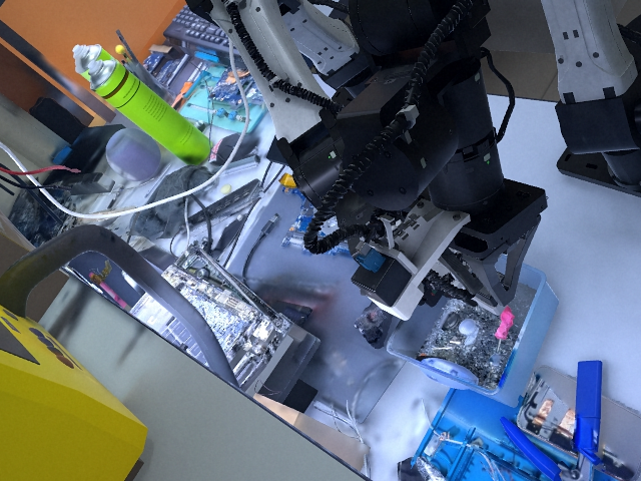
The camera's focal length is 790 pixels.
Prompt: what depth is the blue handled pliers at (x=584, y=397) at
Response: 75.8 centimeters

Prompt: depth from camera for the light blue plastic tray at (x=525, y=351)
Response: 80.7 centimeters

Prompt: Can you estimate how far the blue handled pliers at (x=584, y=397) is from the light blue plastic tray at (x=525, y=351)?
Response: 7.6 centimeters

